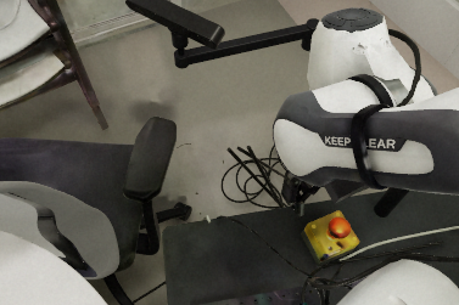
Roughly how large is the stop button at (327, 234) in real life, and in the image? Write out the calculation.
True span ≈ 8.4 cm
Edges: (320, 218), (339, 257)
Span in the image = √((339 - 320)² + (257 - 218)²) = 43 px
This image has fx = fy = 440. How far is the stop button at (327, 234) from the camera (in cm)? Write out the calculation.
Depth = focal length · true span / span in the image = 440 · 8.4 / 43 = 86.0 cm
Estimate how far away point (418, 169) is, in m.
0.310
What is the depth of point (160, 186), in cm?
103.6
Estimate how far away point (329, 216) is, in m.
0.820
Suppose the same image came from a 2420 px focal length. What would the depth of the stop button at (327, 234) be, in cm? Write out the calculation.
Depth = focal length · true span / span in the image = 2420 · 8.4 / 43 = 472.7 cm
